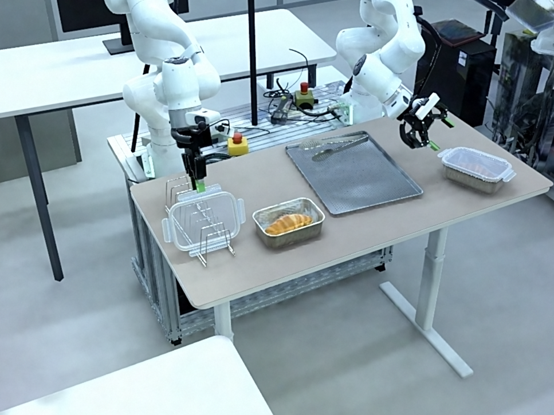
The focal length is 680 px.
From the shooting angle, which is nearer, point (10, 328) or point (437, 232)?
point (437, 232)

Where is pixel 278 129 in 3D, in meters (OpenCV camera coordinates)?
(0.007, -0.314, 2.711)

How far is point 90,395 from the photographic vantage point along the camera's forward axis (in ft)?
4.942

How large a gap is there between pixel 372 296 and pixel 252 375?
661mm

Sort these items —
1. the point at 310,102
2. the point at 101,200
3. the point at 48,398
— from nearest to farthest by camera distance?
the point at 48,398 < the point at 310,102 < the point at 101,200

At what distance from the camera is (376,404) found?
2506mm

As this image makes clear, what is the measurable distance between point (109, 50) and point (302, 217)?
4.721 ft

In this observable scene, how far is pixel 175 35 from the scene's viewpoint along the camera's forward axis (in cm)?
188.8

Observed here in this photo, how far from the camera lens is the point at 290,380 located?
258.7 centimetres

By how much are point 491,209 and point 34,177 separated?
5.744 feet

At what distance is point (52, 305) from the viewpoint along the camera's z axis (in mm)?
2887

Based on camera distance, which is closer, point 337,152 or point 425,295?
point 337,152

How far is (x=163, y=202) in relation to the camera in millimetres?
2083

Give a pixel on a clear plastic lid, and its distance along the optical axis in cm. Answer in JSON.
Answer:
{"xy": [496, 167], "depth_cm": 211.1}

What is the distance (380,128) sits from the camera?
243.1 cm

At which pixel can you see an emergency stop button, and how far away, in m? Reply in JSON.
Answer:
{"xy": [301, 97], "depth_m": 2.803}

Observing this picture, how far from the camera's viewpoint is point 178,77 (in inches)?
67.54

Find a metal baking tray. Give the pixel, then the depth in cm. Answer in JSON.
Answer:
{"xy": [382, 155], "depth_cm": 228.4}

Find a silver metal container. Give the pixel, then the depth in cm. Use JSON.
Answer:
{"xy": [305, 205], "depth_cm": 201.1}

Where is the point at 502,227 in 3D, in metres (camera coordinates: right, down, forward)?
(1.090, 0.096, 3.337)

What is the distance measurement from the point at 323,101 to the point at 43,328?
150.6 cm
